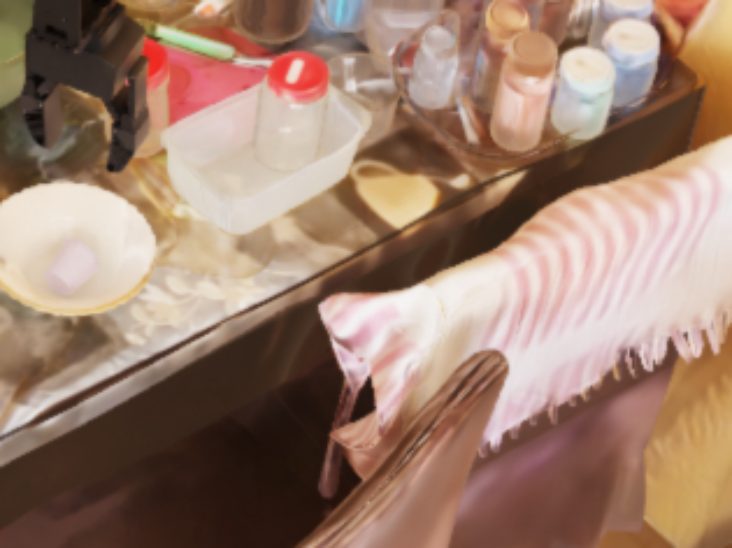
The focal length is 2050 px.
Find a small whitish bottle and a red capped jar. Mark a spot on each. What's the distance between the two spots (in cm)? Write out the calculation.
Small whitish bottle: pixel (440, 61), depth ≈ 197.1 cm
Red capped jar: pixel (284, 138), depth ≈ 190.8 cm
Offset in the image plane ≈ 17.2 cm
Depth offset = 197.1 - 190.8 = 6.3 cm
Total distance = √(offset in the image plane² + depth offset²) = √(17.2² + 6.3²) = 18.3 cm
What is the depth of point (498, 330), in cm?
179.0
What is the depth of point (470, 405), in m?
1.641
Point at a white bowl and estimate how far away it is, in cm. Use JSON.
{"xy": [70, 212], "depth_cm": 187.0}
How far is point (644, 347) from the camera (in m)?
1.986
